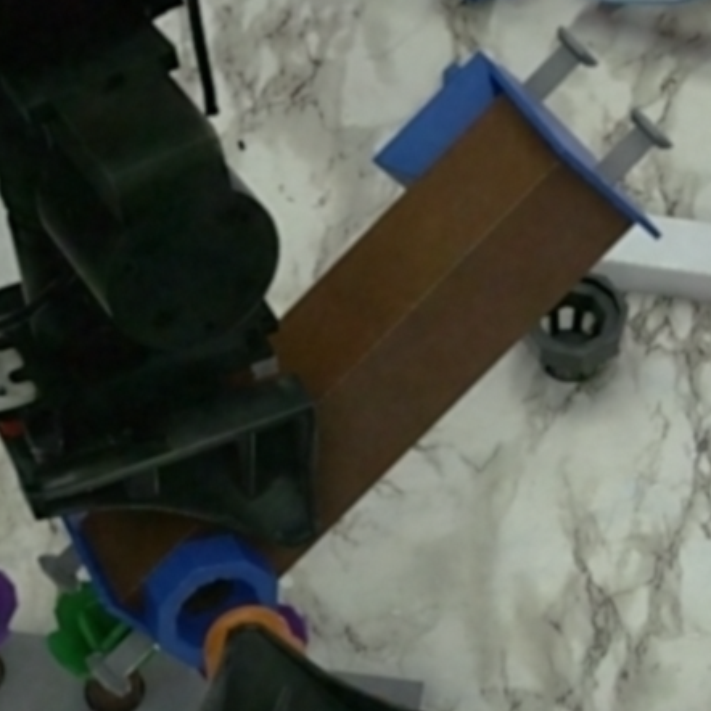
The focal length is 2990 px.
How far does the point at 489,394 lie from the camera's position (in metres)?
1.317

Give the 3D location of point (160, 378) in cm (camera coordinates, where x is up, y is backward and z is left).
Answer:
(-0.8, -99.7, 6.5)

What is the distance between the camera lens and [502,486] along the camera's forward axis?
50.77 inches

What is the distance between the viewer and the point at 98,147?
0.883 m

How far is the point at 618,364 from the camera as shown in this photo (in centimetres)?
132.6

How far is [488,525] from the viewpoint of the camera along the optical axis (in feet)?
4.194

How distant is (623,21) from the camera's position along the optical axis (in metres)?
1.443

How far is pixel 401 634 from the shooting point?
1.248 metres

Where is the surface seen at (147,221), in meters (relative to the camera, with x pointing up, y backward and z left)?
(0.040, -0.883, 0.061)

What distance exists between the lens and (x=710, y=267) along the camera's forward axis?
133.1 cm

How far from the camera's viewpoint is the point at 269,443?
3.405 ft
